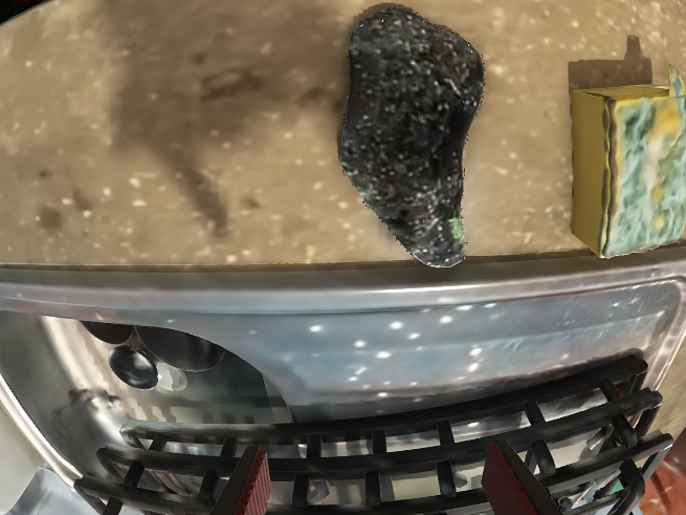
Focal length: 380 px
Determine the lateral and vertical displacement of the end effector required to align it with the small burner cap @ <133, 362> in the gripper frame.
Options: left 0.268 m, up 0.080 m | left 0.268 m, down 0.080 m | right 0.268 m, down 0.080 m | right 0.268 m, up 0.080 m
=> left 0.268 m, down 0.080 m
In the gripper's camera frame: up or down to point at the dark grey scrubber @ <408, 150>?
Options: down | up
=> up
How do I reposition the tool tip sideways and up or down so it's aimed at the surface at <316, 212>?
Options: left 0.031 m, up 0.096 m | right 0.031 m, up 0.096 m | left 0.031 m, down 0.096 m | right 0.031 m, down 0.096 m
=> left 0.031 m, up 0.096 m
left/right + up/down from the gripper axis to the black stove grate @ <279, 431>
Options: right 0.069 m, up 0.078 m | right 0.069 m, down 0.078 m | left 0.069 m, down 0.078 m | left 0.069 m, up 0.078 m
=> left 0.069 m, down 0.078 m
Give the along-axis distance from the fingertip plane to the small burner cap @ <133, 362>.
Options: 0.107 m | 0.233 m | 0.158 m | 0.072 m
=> 0.233 m
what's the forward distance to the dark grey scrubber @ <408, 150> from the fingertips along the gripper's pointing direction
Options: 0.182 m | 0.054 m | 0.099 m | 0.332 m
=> 0.054 m
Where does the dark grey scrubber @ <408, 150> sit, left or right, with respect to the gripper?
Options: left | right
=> right
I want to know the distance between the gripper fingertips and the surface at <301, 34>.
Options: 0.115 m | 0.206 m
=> 0.206 m
